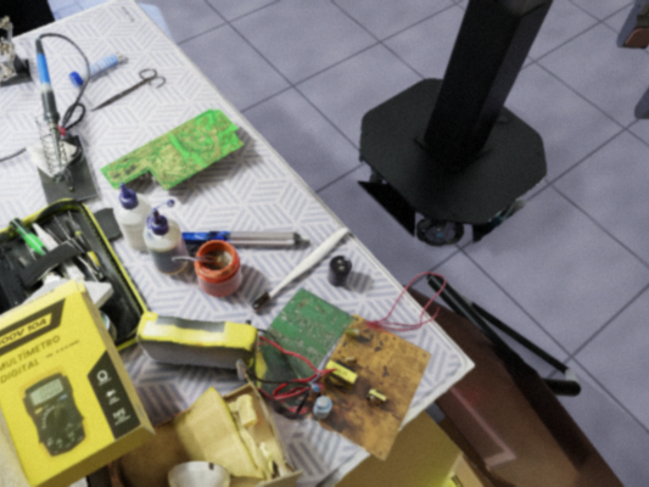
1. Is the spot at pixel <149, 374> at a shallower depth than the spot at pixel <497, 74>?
Yes
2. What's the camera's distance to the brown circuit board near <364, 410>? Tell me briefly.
In camera coordinates, the brown circuit board near <364, 410> has a depth of 738 millimeters.
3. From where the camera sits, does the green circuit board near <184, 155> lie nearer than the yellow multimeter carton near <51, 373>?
No
